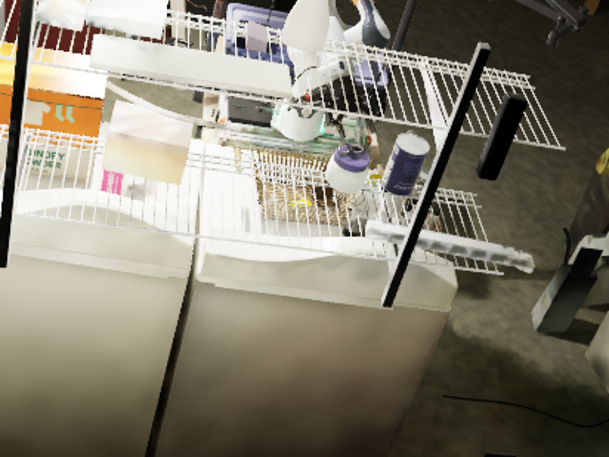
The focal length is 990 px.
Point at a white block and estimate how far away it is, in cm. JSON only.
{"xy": [113, 3], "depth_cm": 206.0}
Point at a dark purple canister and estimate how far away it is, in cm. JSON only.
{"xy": [404, 182], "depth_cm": 246.8}
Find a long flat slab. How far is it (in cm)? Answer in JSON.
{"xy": [164, 67], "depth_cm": 194.6}
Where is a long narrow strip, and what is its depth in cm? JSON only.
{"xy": [451, 244], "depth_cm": 233.9}
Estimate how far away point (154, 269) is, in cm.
248.9
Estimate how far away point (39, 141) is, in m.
2.58
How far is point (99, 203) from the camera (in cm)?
239.0
